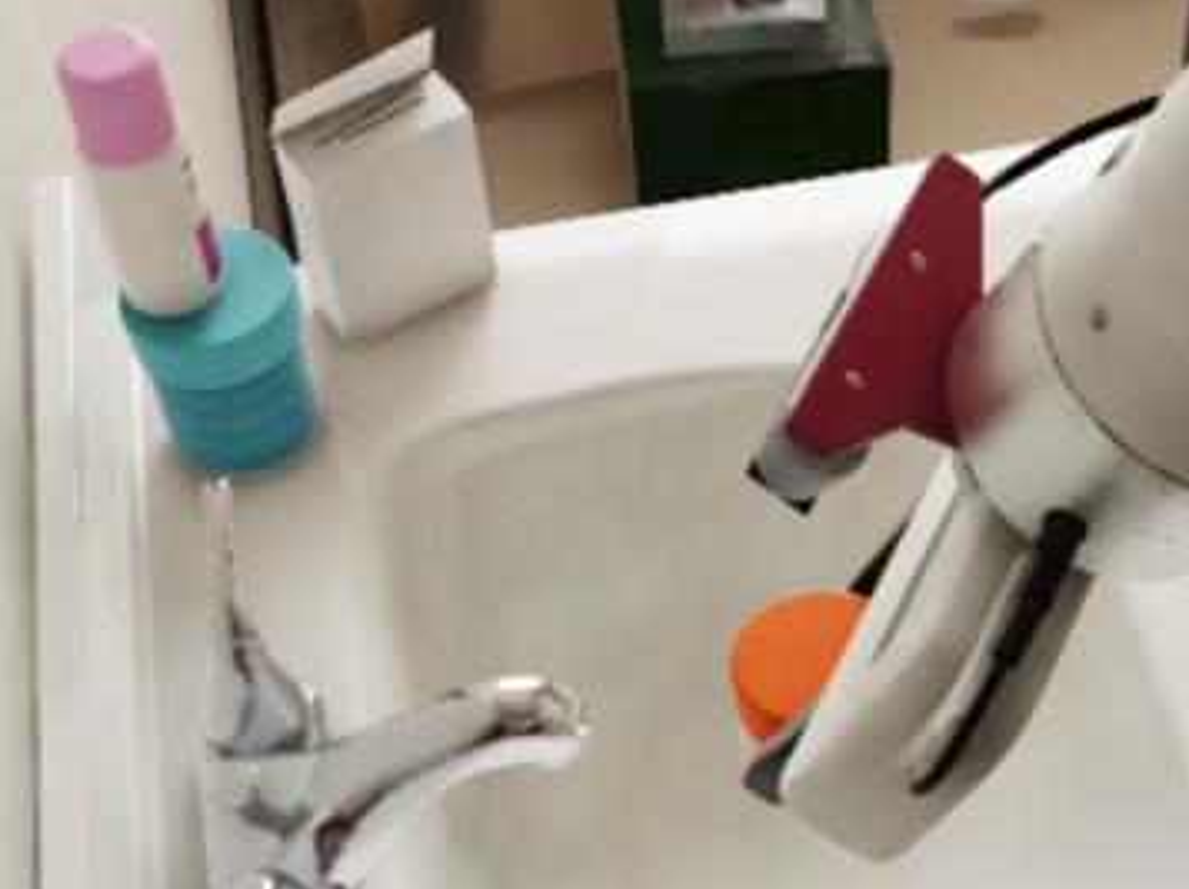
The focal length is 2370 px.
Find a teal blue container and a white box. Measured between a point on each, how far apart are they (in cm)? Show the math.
Teal blue container: at (254, 427), depth ≈ 93.2 cm
White box: at (397, 151), depth ≈ 93.0 cm
Gap in the image plane ≈ 12.2 cm
Depth gap = 93.2 - 93.0 = 0.2 cm
Straight-line distance = √(gap in the image plane² + depth gap²) = √(12.2² + 0.2²) = 12.2 cm
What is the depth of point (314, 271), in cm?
98.0
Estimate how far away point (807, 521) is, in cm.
98.2
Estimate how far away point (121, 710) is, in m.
0.861
